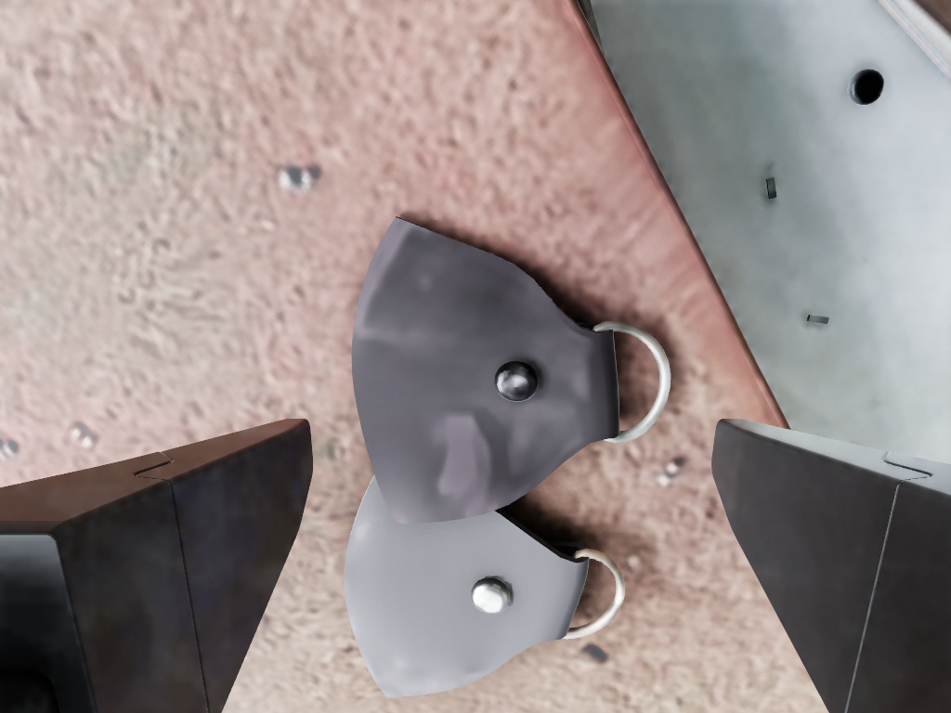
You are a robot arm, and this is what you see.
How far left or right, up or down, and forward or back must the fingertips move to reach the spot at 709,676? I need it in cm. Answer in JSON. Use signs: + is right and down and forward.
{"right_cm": 5.0, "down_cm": 7.8, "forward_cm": 2.5}
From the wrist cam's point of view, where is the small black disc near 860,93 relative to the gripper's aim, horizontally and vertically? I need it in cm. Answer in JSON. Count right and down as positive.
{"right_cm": 8.8, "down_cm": -4.9}
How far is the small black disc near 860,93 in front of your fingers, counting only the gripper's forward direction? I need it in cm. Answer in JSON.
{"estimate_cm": 8.6}
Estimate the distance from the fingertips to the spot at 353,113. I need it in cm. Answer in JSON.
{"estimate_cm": 6.4}
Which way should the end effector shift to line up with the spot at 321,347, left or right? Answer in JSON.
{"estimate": "left"}
